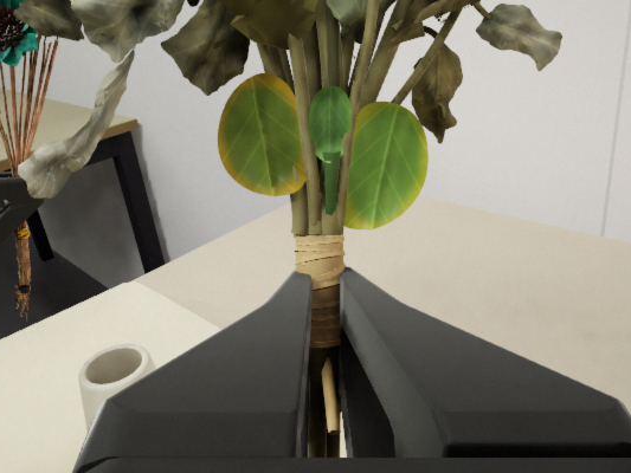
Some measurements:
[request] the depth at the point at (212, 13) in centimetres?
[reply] 11.0cm from the camera.
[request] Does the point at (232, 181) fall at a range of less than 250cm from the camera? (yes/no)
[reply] yes
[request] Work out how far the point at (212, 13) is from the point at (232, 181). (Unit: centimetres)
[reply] The distance is about 121.7cm.
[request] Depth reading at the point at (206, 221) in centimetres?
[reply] 147.7cm.
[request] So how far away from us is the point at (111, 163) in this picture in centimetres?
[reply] It's roughly 177.4cm from the lens.
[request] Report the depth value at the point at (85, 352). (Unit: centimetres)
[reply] 57.6cm, roughly.
